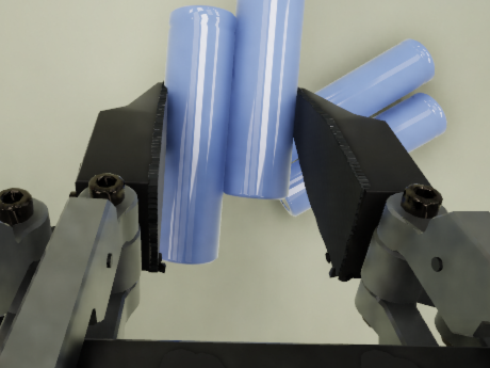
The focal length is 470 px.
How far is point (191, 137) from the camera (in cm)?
11.8
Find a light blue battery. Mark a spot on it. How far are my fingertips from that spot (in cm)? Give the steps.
Where the fingertips would meet: at (226, 93), depth ≈ 13.3 cm
Light blue battery: at (258, 92), depth ≈ 11.8 cm
Ahead = object depth − fingertip depth = 11.8 − 13.3 = -1.5 cm
Right of the fingertips ≈ 0.7 cm
Down from the fingertips ≈ 0.2 cm
Total distance = √(ahead² + right² + down²) = √((-1.5)² + 0.7² + 0.2²) = 1.7 cm
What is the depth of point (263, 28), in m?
0.12
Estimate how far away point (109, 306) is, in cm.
7.5
